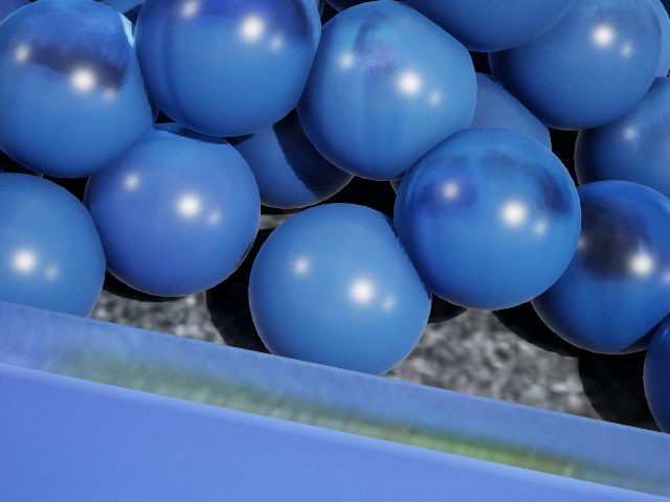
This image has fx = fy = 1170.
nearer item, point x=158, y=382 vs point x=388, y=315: Point x=158, y=382
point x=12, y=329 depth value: 30.3 cm
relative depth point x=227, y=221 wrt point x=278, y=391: 10.3 cm
